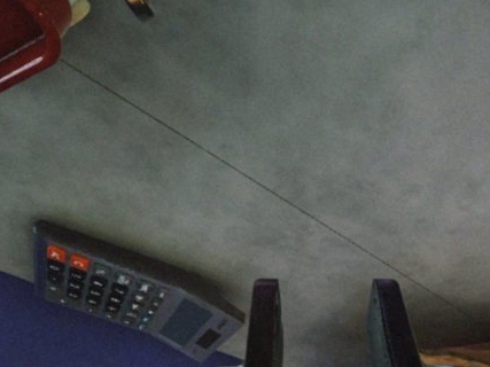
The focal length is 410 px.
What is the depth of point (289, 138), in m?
0.178
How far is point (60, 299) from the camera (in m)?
0.306
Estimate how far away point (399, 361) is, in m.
0.090
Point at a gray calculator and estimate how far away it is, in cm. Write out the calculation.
Location: (160, 296)
Edges: (33, 251), (235, 333)
Size in the image = √((235 − 33)² + (333 − 251)²) = 218 px
Actual size ≈ 14.0 cm
Depth = focal length × actual size / size in the image = 410 × 14.0 / 218 = 26.3 cm
